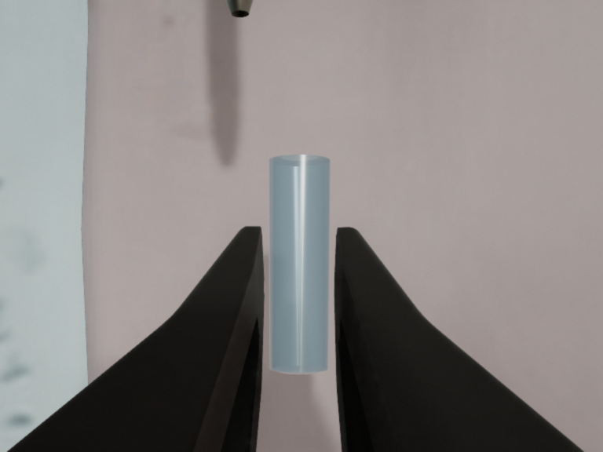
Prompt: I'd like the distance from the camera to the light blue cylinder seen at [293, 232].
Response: ~10.3 cm

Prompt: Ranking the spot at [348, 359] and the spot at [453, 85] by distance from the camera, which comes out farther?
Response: The spot at [453, 85]

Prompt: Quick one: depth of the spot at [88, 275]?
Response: ~17.7 cm

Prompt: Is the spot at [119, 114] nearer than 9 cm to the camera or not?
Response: Nope

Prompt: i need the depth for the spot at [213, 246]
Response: ~17.8 cm

